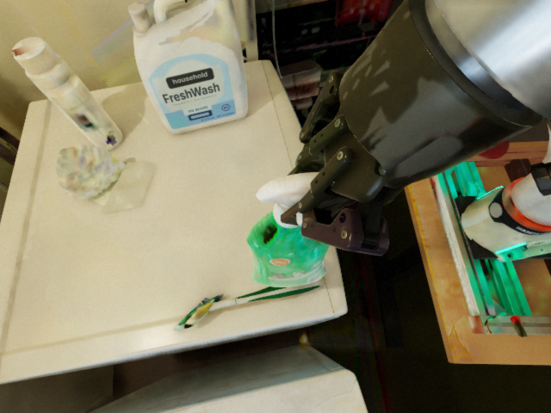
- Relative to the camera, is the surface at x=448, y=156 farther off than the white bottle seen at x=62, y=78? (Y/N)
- N.
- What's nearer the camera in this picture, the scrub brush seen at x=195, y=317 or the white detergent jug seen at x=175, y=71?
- The scrub brush is closer.
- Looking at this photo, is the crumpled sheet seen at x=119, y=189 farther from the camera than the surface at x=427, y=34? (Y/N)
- Y.
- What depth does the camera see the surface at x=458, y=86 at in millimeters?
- About 100 millimetres.
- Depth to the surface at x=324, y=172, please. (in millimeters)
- The surface at x=324, y=172 sits about 183 millimetres away.
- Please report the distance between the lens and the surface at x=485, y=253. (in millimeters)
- That's 721 millimetres.
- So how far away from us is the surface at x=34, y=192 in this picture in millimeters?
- Roughly 596 millimetres from the viewpoint.
